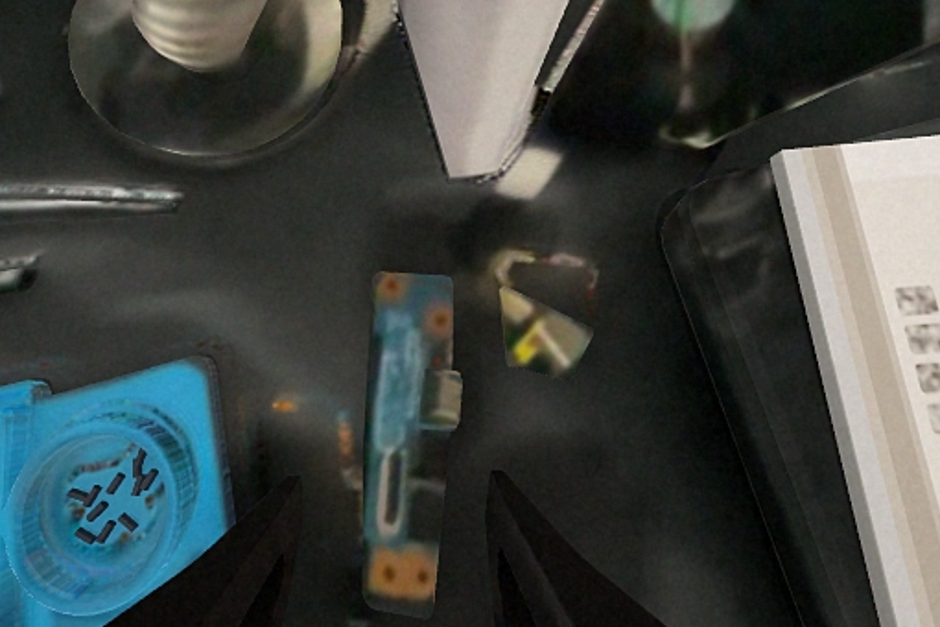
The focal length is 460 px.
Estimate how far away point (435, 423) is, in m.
0.109
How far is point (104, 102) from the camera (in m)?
0.122
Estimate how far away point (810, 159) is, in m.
0.106
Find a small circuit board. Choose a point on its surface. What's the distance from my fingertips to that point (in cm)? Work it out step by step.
Where the fingertips would meet: at (394, 496), depth ≈ 10.4 cm
Small circuit board: at (404, 373), depth ≈ 11.6 cm
Forward = object depth - fingertip depth = 11.6 - 10.4 = 1.2 cm
Right of the fingertips ≈ 0.1 cm
Down from the fingertips ≈ -2.4 cm
Total distance = sqrt(forward^2 + right^2 + down^2) = sqrt(1.2^2 + 0.1^2 + (-2.4)^2) = 2.7 cm
